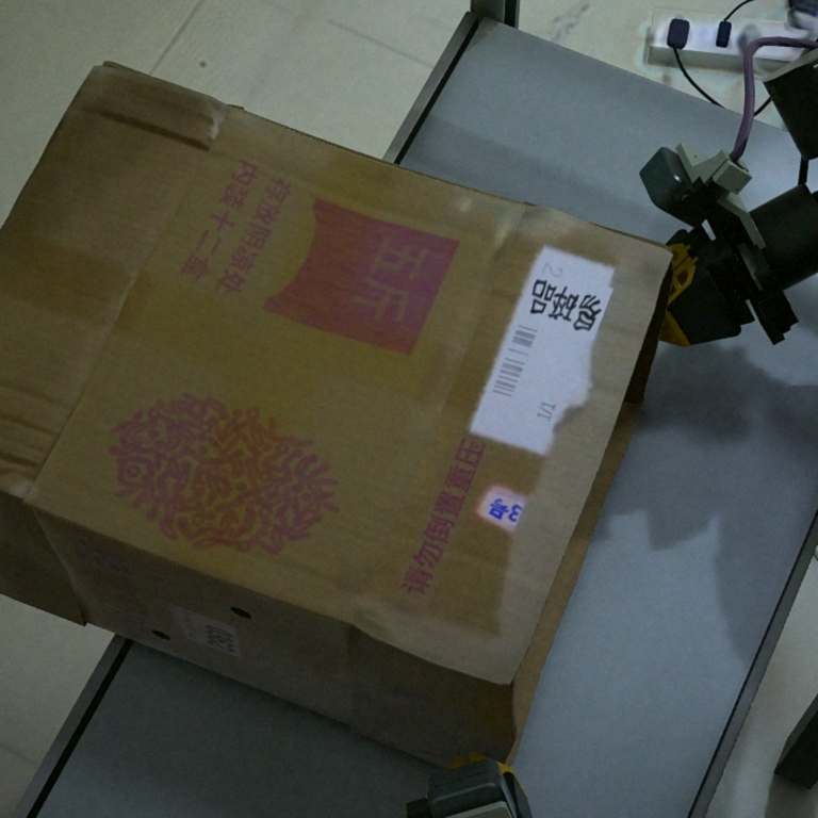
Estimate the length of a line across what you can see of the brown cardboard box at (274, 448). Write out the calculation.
Actual span ≈ 34.2 cm
Opposite edges: (194, 663), (383, 159)
Span in pixels = √((383 - 194)² + (663 - 159)²) = 538 px
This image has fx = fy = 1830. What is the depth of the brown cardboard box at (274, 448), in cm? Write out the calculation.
Depth = focal length · actual span / span in pixels = 1830 · 34.2 / 538 = 116.3 cm
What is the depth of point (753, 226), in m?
1.159
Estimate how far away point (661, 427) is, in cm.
128.6
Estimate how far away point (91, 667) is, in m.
2.040
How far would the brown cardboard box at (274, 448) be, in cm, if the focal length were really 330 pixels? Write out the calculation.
Depth = focal length · actual span / span in pixels = 330 · 34.2 / 538 = 21.0 cm
